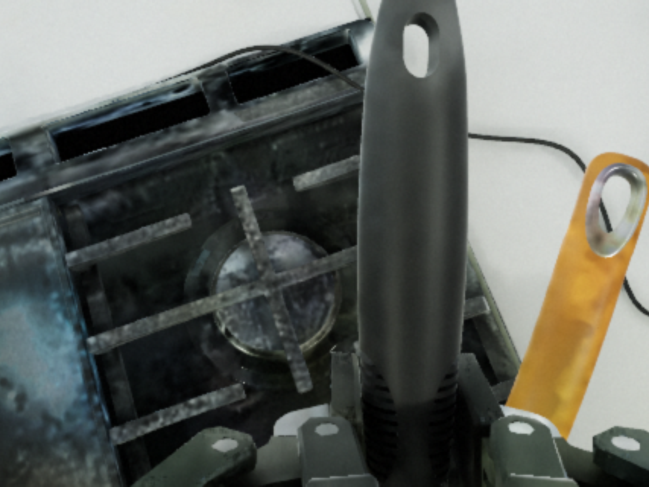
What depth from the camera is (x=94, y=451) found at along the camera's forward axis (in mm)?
439

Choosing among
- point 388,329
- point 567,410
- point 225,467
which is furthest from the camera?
point 567,410

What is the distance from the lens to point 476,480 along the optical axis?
0.149 m

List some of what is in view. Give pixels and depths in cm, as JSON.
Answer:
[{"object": "black stovetop", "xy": [129, 434], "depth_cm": 43.7}, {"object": "dark grey utensil", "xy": [420, 113], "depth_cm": 14.6}, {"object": "kitchenware", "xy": [585, 270], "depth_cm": 28.6}]

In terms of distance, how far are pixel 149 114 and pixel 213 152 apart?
0.059 m

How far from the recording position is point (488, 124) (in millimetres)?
528

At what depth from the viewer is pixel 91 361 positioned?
459mm

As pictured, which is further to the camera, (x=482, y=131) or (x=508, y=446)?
(x=482, y=131)

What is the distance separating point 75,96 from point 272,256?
204 millimetres

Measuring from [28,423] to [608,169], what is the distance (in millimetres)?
374

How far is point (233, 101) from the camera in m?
0.504

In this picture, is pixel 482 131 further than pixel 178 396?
Yes

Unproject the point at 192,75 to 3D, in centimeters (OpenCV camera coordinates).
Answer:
(-9.7, -12.3, 51.1)

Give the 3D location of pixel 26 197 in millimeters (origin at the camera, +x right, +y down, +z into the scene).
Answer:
(-207, -32, 485)

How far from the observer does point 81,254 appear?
0.473m

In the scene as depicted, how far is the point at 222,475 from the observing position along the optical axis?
4.89 inches

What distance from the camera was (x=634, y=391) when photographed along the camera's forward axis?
466 mm

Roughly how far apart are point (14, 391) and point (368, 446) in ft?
1.183
